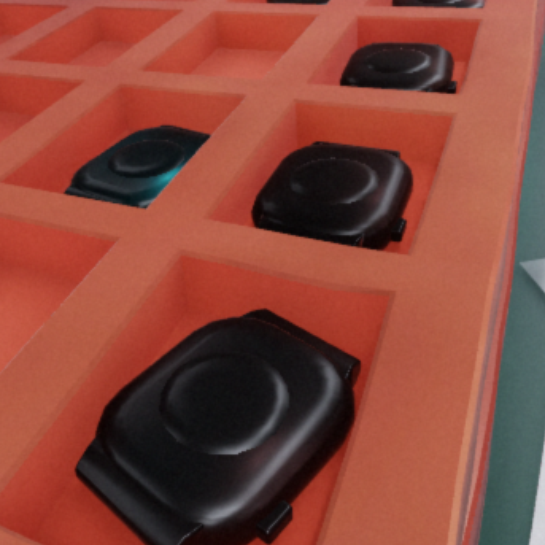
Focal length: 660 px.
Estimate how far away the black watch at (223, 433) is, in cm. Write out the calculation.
True size: about 5.4 cm
Edges: (135, 535), (311, 333)
Size in pixels = sqrt((311 - 135)^2 + (535 - 333)^2) = 268 px
Distance = focal length * true size / size in pixels = 660 * 5.4 / 268 = 13.3 cm
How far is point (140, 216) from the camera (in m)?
0.17
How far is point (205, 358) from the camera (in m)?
0.14
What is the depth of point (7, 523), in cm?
11.2
